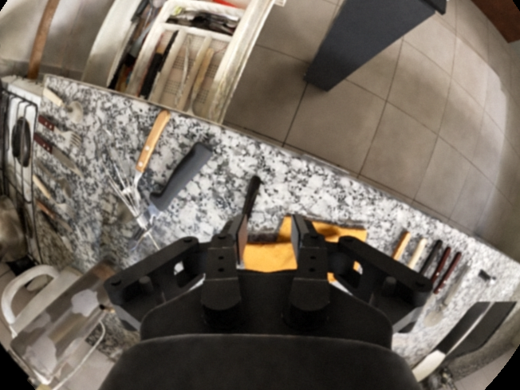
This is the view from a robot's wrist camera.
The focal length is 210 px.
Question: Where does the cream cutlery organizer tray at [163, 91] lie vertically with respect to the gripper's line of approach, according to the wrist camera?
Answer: up by 172 mm

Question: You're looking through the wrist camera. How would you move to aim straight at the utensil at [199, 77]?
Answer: left by 136 mm, up by 189 mm

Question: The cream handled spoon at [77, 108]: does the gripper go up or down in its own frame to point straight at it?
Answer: up

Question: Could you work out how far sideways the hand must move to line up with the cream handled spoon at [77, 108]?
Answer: left by 318 mm

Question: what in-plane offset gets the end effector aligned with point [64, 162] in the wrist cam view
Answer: left by 365 mm, up by 43 mm

